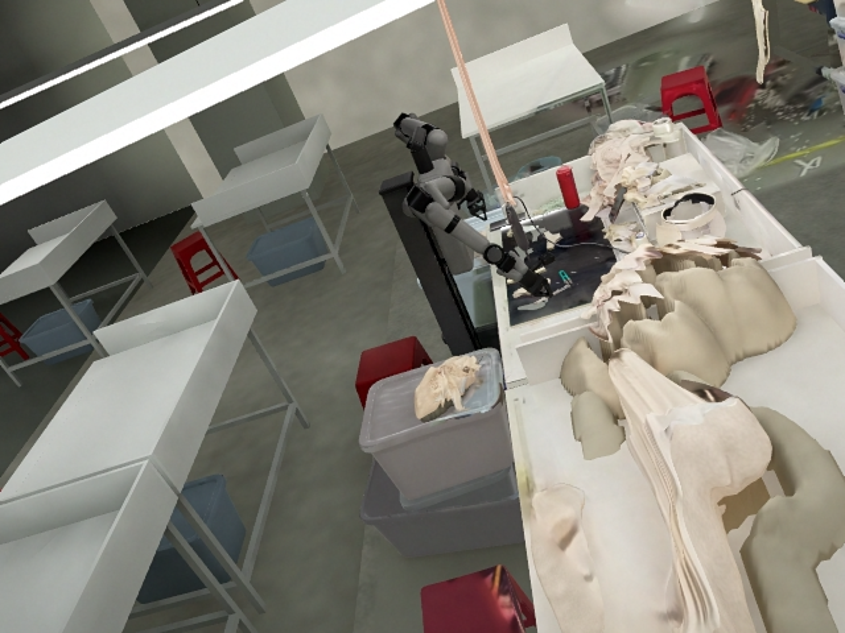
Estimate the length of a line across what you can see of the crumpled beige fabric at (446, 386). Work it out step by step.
Physical size ~ 21.8 cm
Opposite edges: (414, 396), (475, 379)
Size in pixels = sqrt((475 - 414)**2 + (396 - 379)**2) = 63 px
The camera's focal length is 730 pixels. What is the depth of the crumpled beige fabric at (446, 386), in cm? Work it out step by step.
Distance from the camera = focal length * physical size / size in pixels = 730 * 21.8 / 63 = 252.6 cm
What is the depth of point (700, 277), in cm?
190.2
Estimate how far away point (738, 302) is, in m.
1.91
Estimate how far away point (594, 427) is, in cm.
190.4
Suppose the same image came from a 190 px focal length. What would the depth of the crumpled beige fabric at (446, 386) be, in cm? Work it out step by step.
Distance from the camera = focal length * physical size / size in pixels = 190 * 21.8 / 63 = 65.7 cm
